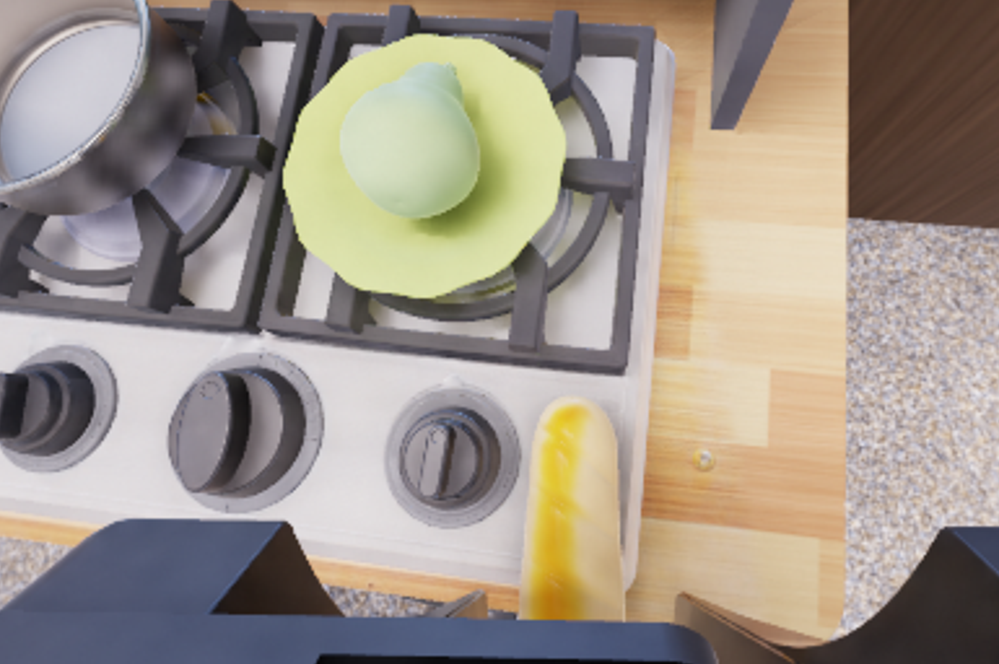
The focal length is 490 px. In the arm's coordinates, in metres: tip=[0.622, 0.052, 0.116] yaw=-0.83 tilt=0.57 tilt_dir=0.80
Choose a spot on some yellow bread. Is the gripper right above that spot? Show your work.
Yellow bread: pixel (582, 478)
Where the gripper would land: (581, 584)
Offset right in the image: about 0.002 m
Offset up in the image: about 0.036 m
Image right, in the arm's axes = (cos(yaw), sin(yaw)) = (cos(-0.83), sin(-0.83)) = (0.675, -0.738)
Image up, in the arm's axes = (-sin(yaw), cos(yaw)) = (0.738, 0.675)
Move = offset right * image right + offset up * image up = 0.002 * (0.675, -0.738) + 0.036 * (0.738, 0.675) = (0.028, 0.023) m
Goal = tip + move = (0.622, 0.052) + (0.028, 0.023) = (0.650, 0.075) m
Length of the move = sqrt(0.028^2 + 0.023^2) = 0.036 m
Lined up (within 0.02 m)? 0.036 >= 0.02, so no
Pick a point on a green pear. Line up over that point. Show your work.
Green pear: pixel (385, 154)
Where the gripper would land: (581, 584)
Offset right in the image: about -0.052 m
Offset up in the image: about 0.124 m
Image right, in the arm's axes = (cos(yaw), sin(yaw)) = (cos(-0.83), sin(-0.83)) = (0.675, -0.738)
Image up, in the arm's axes = (-sin(yaw), cos(yaw)) = (0.738, 0.675)
Move = offset right * image right + offset up * image up = -0.052 * (0.675, -0.738) + 0.124 * (0.738, 0.675) = (0.056, 0.122) m
Goal = tip + move = (0.622, 0.052) + (0.056, 0.122) = (0.678, 0.174) m
Length of the move = sqrt(0.056^2 + 0.122^2) = 0.134 m
Lined up to begin with (within 0.02 m)? 0.134 >= 0.02, so no
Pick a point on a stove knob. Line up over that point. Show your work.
Stove knob: pixel (232, 450)
Where the gripper would land: (581, 584)
Offset right in the image: about -0.114 m
Offset up in the image: about 0.044 m
Image right, in the arm's axes = (cos(yaw), sin(yaw)) = (cos(-0.83), sin(-0.83)) = (0.675, -0.738)
Image up, in the arm's axes = (-sin(yaw), cos(yaw)) = (0.738, 0.675)
Move = offset right * image right + offset up * image up = -0.114 * (0.675, -0.738) + 0.044 * (0.738, 0.675) = (-0.044, 0.114) m
Goal = tip + move = (0.622, 0.052) + (-0.044, 0.114) = (0.578, 0.166) m
Length of the move = sqrt((-0.044)^2 + 0.114^2) = 0.122 m
Lined up to begin with (within 0.02 m)? 0.122 >= 0.02, so no
